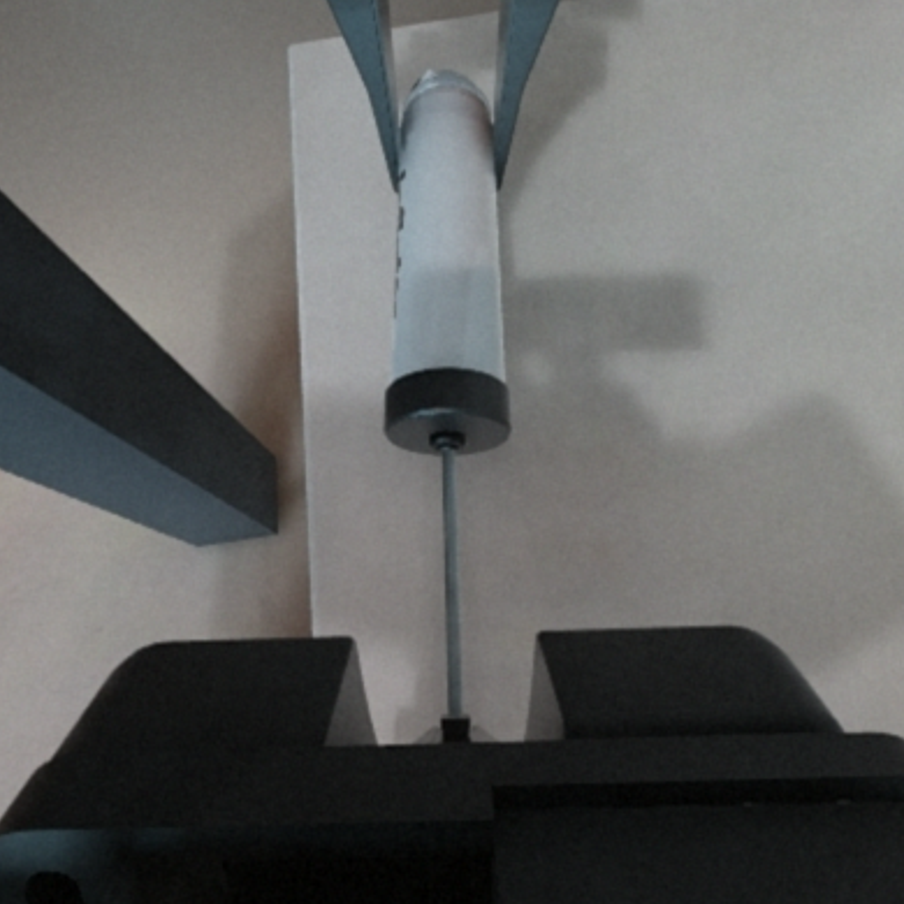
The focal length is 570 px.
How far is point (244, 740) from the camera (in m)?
0.04
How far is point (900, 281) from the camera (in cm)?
22.7
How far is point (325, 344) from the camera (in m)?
0.23
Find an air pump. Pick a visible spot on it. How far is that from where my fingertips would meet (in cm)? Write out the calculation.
Where the fingertips would meet: pixel (454, 740), depth ≈ 14.4 cm
Air pump: pixel (453, 181), depth ≈ 18.4 cm
Forward = object depth - fingertip depth = 18.4 - 14.4 = 4.0 cm
Right of the fingertips ≈ 0.1 cm
Down from the fingertips ≈ -15.6 cm
Straight-line distance = sqrt(forward^2 + right^2 + down^2) = sqrt(4.0^2 + 0.1^2 + (-15.6)^2) = 16.1 cm
